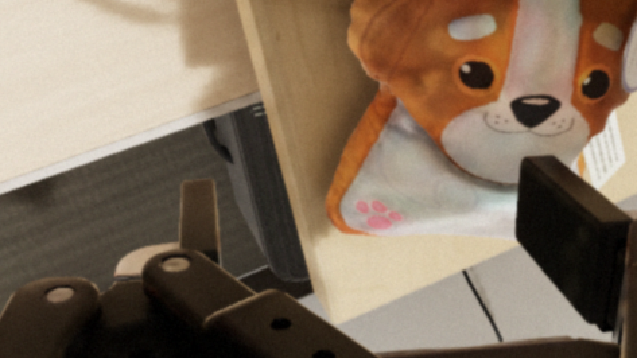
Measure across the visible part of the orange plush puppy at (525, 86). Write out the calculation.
Actual size ≈ 8.1 cm
Opposite edges: (362, 65), (627, 100)
Size in pixels = √((627 - 362)² + (100 - 65)²) = 267 px
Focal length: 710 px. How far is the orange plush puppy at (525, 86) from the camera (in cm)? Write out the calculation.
Depth = focal length × actual size / size in pixels = 710 × 8.1 / 267 = 21.5 cm
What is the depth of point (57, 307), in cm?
10.8
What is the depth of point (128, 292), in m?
0.121
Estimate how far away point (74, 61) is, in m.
0.301
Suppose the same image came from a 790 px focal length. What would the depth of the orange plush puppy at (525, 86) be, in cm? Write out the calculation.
Depth = focal length × actual size / size in pixels = 790 × 8.1 / 267 = 24.0 cm
